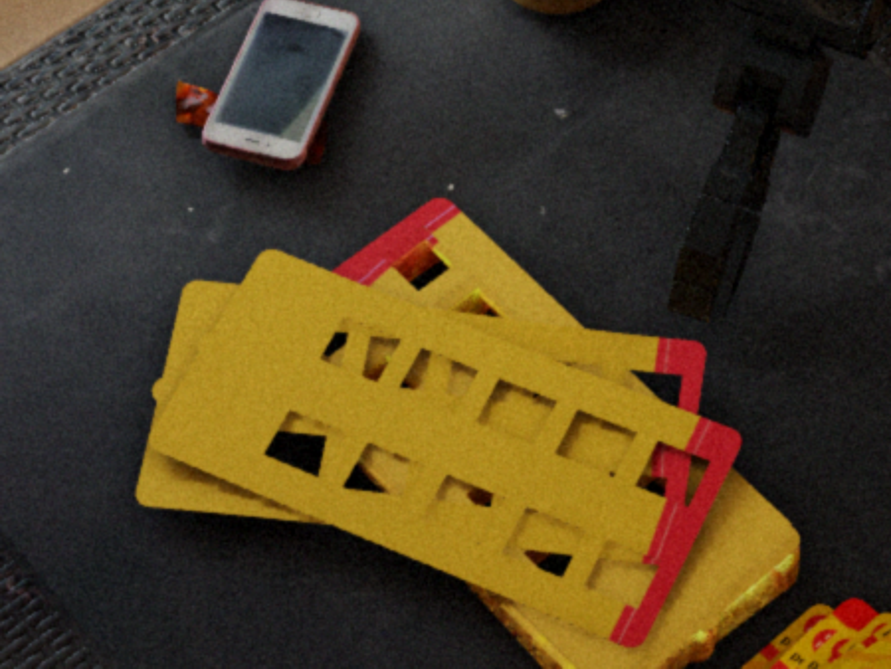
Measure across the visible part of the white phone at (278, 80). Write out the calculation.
True size ~ 7.2 cm
Endpoints: (235, 61), (328, 102)
Size in pixels = sqrt((328 - 235)**2 + (102 - 61)**2) = 102 px
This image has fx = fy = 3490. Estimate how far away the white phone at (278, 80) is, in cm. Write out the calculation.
Distance = focal length * true size / size in pixels = 3490 * 7.2 / 102 = 246.4 cm
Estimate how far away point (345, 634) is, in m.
2.109
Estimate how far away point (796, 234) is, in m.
2.281
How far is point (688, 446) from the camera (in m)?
2.154
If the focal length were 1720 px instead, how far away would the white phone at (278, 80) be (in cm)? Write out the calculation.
Distance = focal length * true size / size in pixels = 1720 * 7.2 / 102 = 121.4 cm
